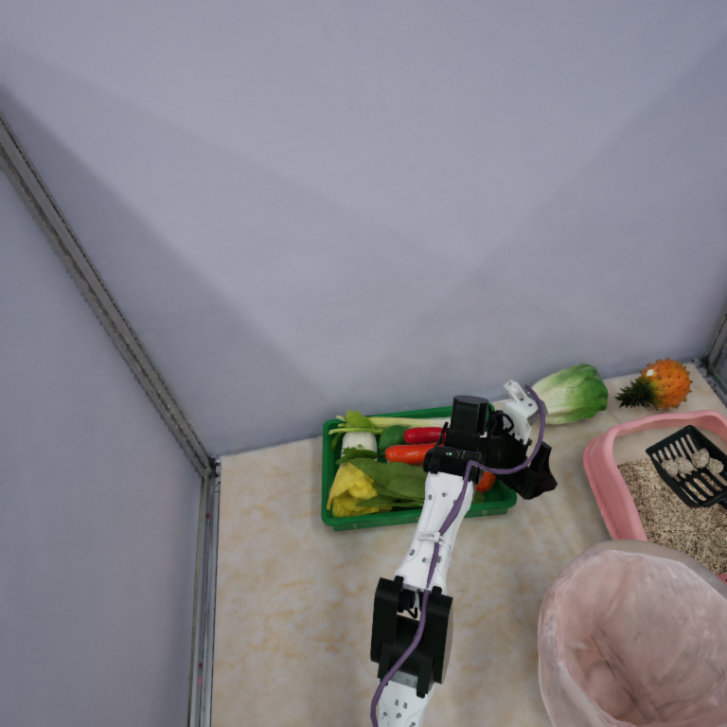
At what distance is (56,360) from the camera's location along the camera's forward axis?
0.807 meters

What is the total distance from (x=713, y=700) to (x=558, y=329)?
2.300 ft

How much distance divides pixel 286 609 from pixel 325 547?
0.133 metres

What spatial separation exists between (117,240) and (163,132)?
0.204m

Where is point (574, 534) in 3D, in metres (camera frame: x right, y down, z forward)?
(0.397, 0.322, 1.064)

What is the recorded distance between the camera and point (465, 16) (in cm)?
73.8

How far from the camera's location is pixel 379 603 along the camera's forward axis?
2.219 ft

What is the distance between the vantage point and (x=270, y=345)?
111.3 cm

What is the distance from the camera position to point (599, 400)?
118.3cm

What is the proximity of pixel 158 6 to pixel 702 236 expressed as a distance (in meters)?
0.985

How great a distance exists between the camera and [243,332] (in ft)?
3.544

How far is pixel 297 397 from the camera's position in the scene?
1.237 meters

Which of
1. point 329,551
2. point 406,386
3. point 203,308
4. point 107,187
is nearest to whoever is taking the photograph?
point 107,187

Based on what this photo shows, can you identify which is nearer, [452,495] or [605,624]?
[452,495]

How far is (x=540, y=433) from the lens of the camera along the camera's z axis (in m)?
0.837

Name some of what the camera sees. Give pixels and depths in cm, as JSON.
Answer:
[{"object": "spiky orange fruit", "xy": [665, 393], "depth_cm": 116.4}, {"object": "black litter scoop", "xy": [701, 440], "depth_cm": 88.5}]

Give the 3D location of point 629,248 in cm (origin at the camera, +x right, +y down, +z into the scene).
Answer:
(49.9, -21.6, 106.2)

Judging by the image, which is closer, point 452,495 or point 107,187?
point 452,495
